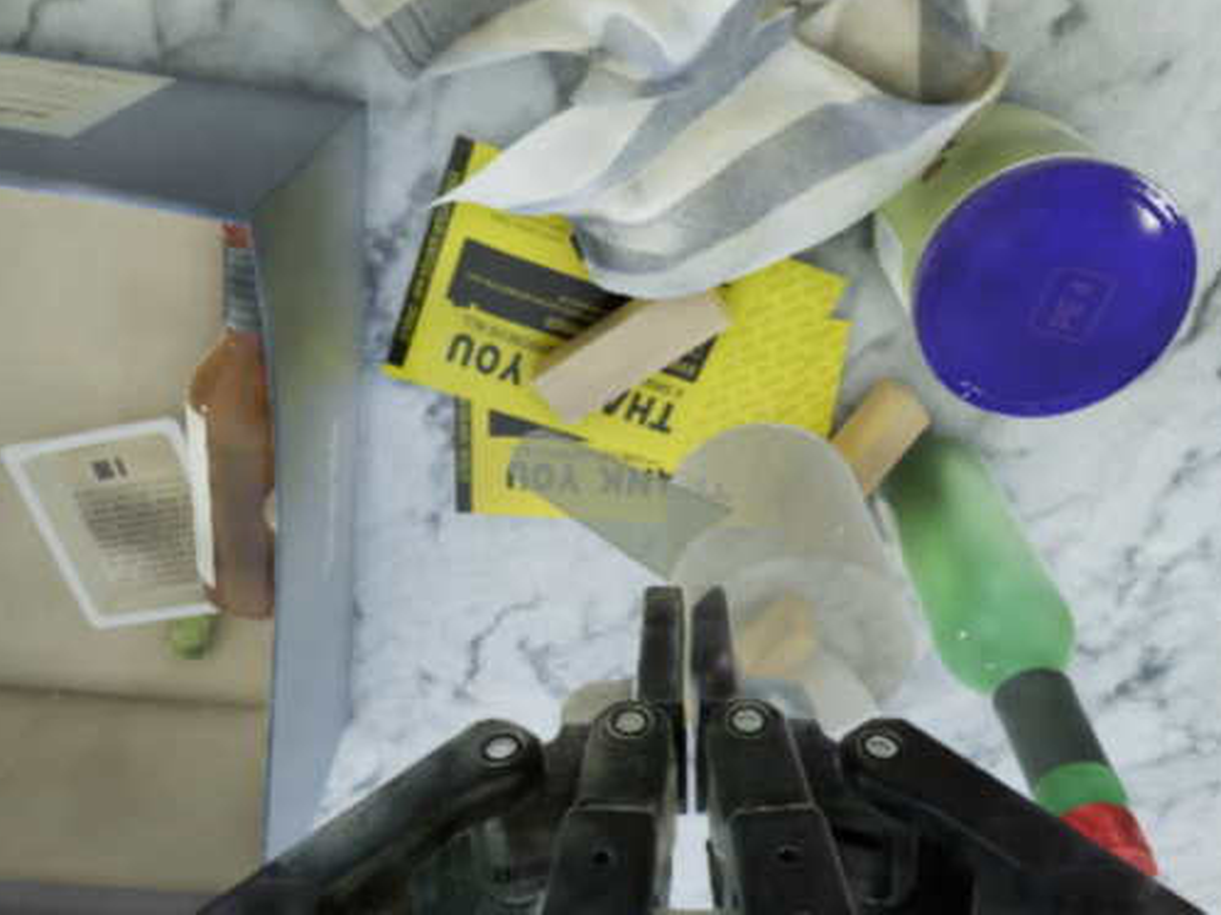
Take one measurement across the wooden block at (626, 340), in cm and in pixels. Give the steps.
Actual span ≈ 2.8 cm
Edge pixels: (609, 314), (649, 377)
Span in pixels = √((649 − 609)² + (377 − 314)²) = 75 px
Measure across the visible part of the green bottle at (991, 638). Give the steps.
Actual span ≈ 4.7 cm
Edge pixels: (941, 664), (1066, 601)
Span in pixels = √((1066 − 941)² + (664 − 601)²) = 140 px
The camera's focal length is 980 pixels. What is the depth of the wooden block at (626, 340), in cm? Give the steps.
Distance = focal length × actual span ÷ span in pixels = 980 × 2.8 ÷ 75 = 36.6 cm
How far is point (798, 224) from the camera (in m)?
0.31
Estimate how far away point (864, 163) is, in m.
0.29
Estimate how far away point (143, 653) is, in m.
0.45
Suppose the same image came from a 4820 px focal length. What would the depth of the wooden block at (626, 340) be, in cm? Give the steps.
Distance = focal length × actual span ÷ span in pixels = 4820 × 2.8 ÷ 75 = 179.9 cm
